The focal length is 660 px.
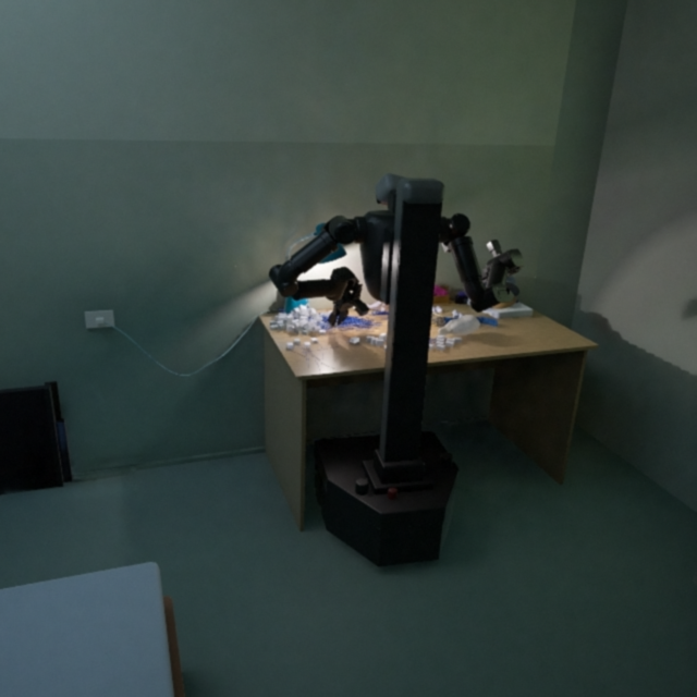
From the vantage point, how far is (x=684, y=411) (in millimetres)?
3110

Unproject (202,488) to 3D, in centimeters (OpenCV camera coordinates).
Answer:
(-69.6, 66.5, 312.3)

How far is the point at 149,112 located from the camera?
8.876 ft

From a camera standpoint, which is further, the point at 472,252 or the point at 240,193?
the point at 240,193

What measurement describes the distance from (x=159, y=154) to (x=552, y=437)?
7.469ft

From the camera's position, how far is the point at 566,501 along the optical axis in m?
3.14

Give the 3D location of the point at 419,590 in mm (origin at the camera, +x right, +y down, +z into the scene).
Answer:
(276, 937, 2540)

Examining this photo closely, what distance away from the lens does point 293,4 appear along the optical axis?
2736mm

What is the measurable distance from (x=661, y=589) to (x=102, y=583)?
2088mm

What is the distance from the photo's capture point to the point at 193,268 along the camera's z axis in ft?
9.83

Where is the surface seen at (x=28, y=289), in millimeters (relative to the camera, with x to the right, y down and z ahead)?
(-1362, -253, 2799)

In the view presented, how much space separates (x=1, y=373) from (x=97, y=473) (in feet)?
2.15

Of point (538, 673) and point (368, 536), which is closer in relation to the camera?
point (538, 673)

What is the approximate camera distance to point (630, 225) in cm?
333.7

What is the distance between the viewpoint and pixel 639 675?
7.235 feet

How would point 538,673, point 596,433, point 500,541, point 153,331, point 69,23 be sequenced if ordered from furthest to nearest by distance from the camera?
point 596,433 > point 153,331 > point 500,541 > point 69,23 > point 538,673

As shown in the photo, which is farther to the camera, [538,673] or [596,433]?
[596,433]

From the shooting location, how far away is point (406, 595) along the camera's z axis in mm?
2515

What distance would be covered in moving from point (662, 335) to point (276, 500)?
2.02 metres

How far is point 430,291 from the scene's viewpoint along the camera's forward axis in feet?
7.90

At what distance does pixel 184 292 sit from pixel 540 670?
6.899 feet

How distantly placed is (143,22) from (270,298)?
1273 mm

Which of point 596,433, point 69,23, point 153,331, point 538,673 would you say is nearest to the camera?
point 538,673
